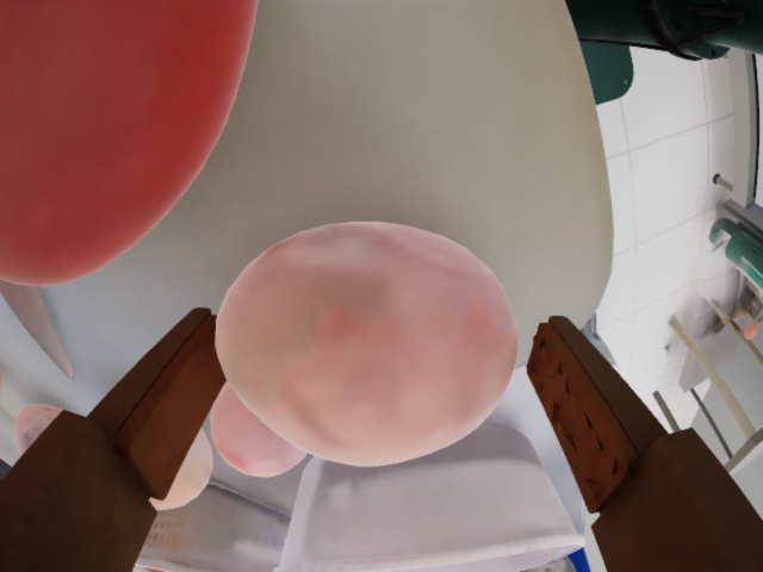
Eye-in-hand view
teleop check: sideways distance from claw to the spot at pixel (200,305)?
Left by 49 mm.
teleop check: sideways distance from claw to the spot at pixel (316,496)?
Left by 33 mm.
teleop check: sideways distance from claw to the spot at pixel (459,501)?
Right by 34 mm.
Going by the picture from the wrist, should the gripper shift up or shift down to point at the spot at pixel (316,496)?
Down.
How far in front of the end effector tip, along its axis, is the spot at pixel (316,496)?
Around 42 mm.
